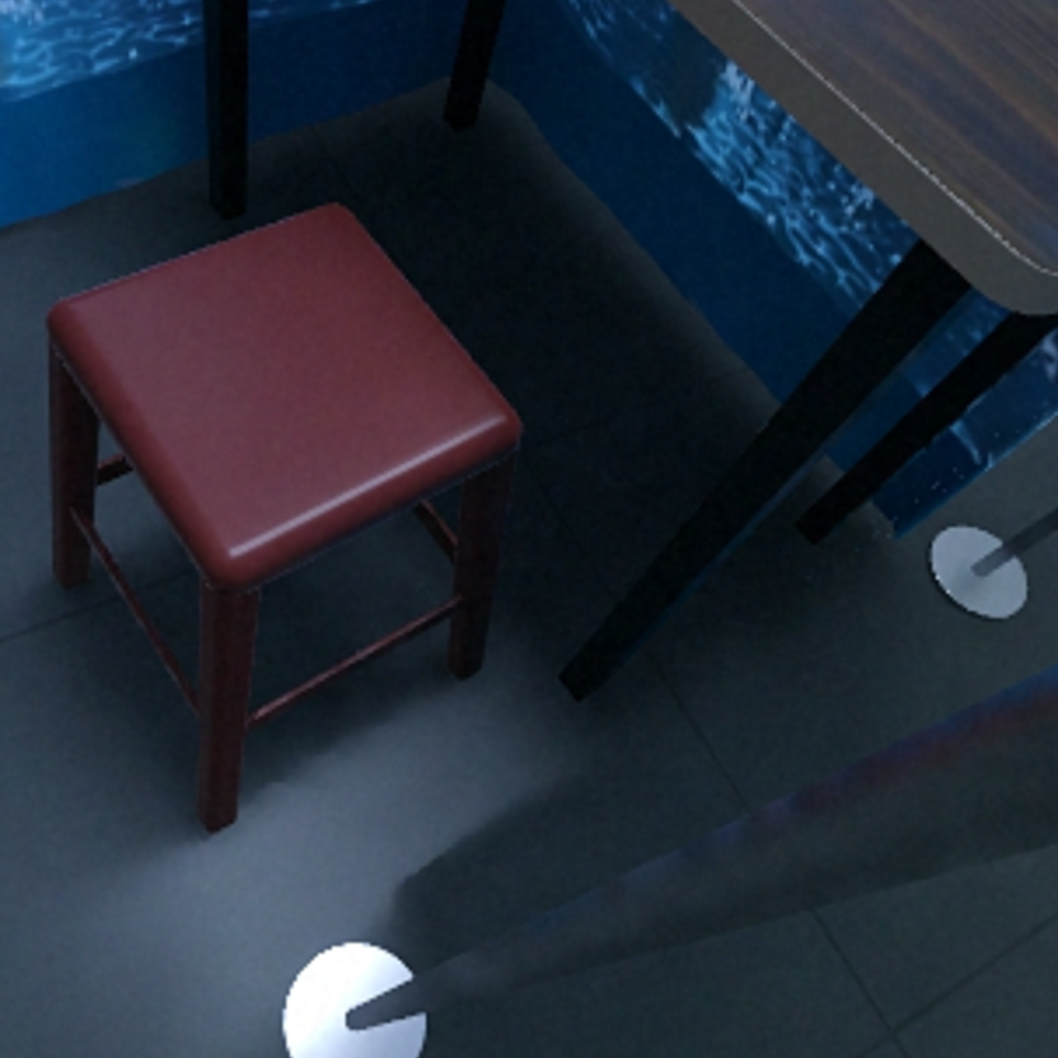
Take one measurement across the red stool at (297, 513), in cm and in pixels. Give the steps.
True size ≈ 39.0 cm
Edge pixels: (150, 267), (381, 655)
Size in the image = sqrt((381 - 150)^2 + (655 - 267)^2) = 452 px
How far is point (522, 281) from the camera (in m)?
1.410
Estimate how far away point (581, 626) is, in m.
1.168
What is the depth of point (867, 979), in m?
1.032
